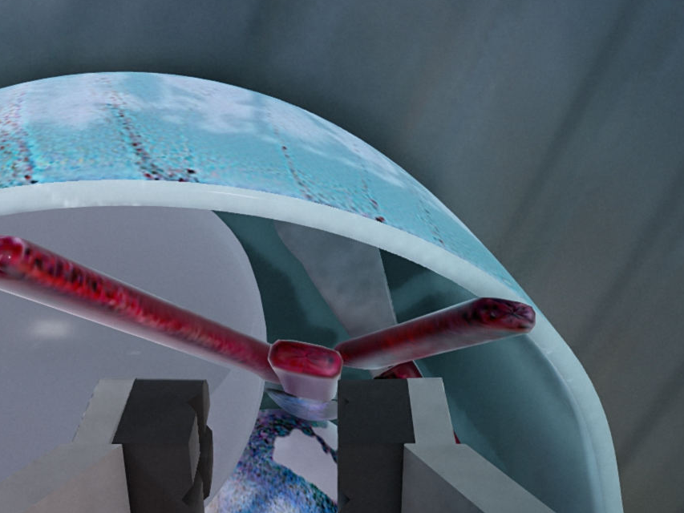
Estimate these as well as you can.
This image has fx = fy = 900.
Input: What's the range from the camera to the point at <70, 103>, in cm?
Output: 17.1 cm
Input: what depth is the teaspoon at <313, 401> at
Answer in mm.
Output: 228 mm
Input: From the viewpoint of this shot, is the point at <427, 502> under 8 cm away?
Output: No
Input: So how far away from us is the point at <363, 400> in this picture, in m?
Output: 0.117 m
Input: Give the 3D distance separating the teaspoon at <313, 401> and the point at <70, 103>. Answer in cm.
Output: 9.8 cm
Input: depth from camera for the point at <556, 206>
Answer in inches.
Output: 10.1 in
